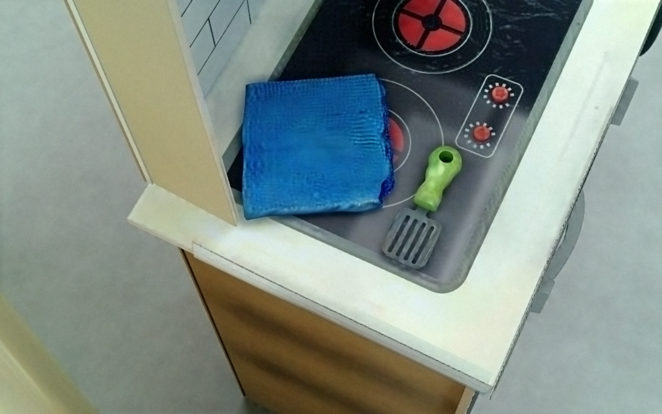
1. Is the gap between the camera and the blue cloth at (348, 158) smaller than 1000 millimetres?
Yes.
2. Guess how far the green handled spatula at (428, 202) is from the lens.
711 millimetres.
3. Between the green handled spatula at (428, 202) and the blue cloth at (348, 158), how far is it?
68 millimetres.
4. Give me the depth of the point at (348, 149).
737 millimetres.
